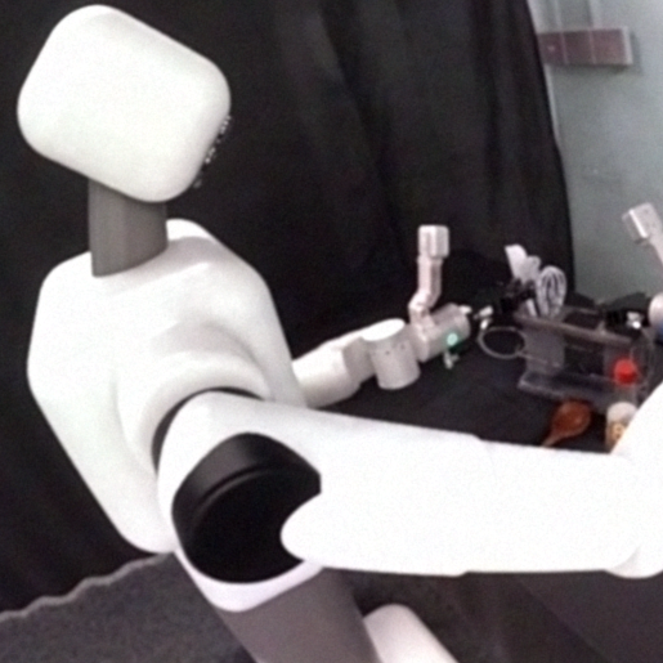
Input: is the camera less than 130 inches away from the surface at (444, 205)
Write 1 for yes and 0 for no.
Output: 1
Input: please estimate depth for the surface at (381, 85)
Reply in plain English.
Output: The z-distance from the camera to the surface at (381, 85) is 52.8 inches.
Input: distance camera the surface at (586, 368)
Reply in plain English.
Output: Seen from the camera, the surface at (586, 368) lies at a depth of 37.2 inches.
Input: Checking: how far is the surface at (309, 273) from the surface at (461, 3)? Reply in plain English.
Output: Measured point to point, the surface at (309, 273) and the surface at (461, 3) are 33.4 inches apart.
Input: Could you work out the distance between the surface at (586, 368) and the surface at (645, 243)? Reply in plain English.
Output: A string stretched from the surface at (586, 368) to the surface at (645, 243) would measure 15.7 inches.
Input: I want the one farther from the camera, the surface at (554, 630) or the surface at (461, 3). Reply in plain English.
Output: Between the surface at (461, 3) and the surface at (554, 630), the one that lies farther from the camera is the surface at (461, 3).
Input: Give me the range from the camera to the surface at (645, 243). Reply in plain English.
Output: Along the camera's viewing axis, the surface at (645, 243) is 23.6 inches out.
